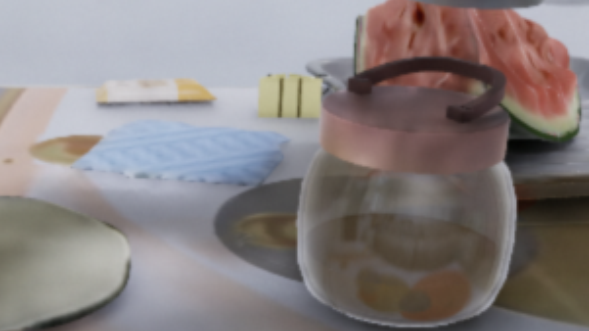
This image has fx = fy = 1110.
Q: What's the depth of the point at 386,96 in this frame?
A: roughly 0.559 m
Q: What's the depth of the point at 415,169 in this frame?
A: roughly 0.507 m
Q: What's the depth of the blue cloth near 151,151 in this frame?
A: roughly 0.785 m
Q: What's the depth of the glass jar near 351,230 in this frame?
A: roughly 0.521 m
